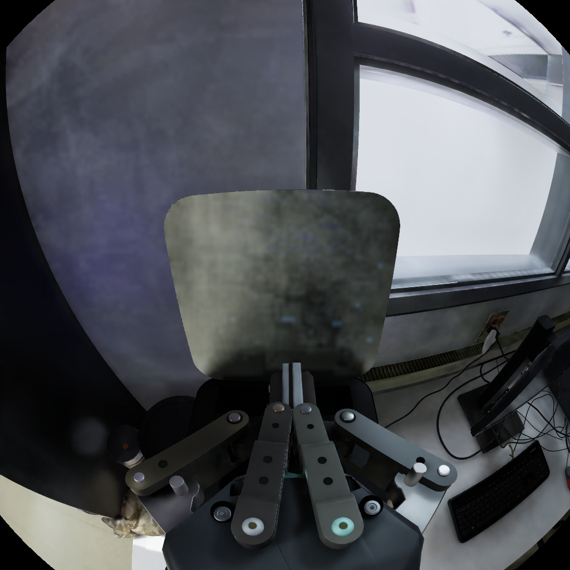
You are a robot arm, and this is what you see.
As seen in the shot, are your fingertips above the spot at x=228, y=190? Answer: no
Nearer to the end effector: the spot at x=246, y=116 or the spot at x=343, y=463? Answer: spot at x=343, y=463
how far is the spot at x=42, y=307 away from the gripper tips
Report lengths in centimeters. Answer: 41.2
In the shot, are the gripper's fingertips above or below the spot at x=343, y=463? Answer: above
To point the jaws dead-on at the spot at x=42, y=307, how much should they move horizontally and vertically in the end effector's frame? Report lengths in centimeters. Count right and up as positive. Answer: -39.3, -2.1
